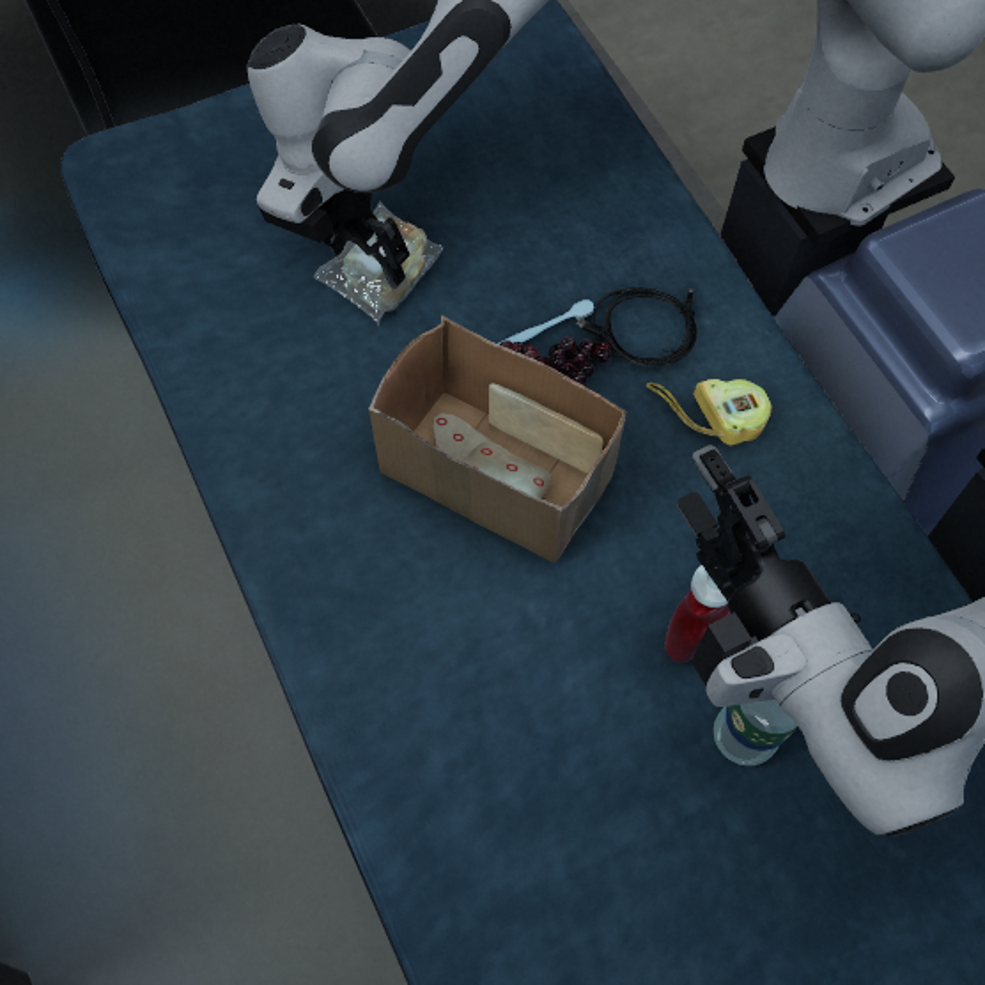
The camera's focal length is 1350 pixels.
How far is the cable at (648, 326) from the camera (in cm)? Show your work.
Actual size ≈ 14.0 cm
Edges: (579, 326), (696, 326)
Apparent size = 696 - 579 = 117 px
Depth = focal length * actual size / apparent size = 1350 * 14.0 / 117 = 161.5 cm
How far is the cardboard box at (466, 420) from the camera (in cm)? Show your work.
Actual size ≈ 26.7 cm
Edges: (384, 377), (602, 492)
Apparent size = sqrt((602 - 384)^2 + (492 - 377)^2) = 246 px
Depth = focal length * actual size / apparent size = 1350 * 26.7 / 246 = 146.5 cm
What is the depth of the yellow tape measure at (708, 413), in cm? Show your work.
Actual size ≈ 6.6 cm
Edges: (708, 379), (708, 435)
Apparent size = 435 - 379 = 56 px
Depth = focal length * actual size / apparent size = 1350 * 6.6 / 56 = 159.1 cm
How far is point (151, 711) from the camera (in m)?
2.182
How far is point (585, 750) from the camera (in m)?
1.381
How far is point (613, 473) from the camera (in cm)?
153.1
